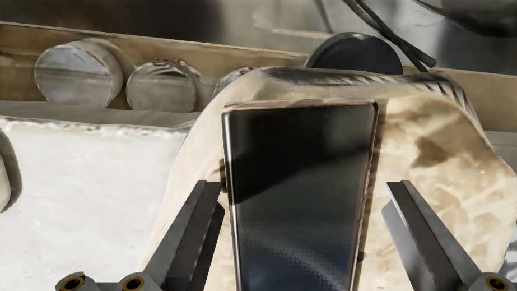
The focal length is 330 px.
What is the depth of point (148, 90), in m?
0.384
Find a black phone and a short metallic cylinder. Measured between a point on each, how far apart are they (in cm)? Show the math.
Black phone: pixel (282, 267), depth ≈ 19.9 cm
Short metallic cylinder: pixel (94, 78), depth ≈ 34.8 cm
Difference across the image ≈ 25.4 cm
Depth difference = 34.8 - 19.9 = 14.9 cm
Distance = √(difference across the image² + depth difference²) = √(25.4² + 14.9²) = 29.4 cm
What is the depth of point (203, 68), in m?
0.400
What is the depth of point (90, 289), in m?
0.096
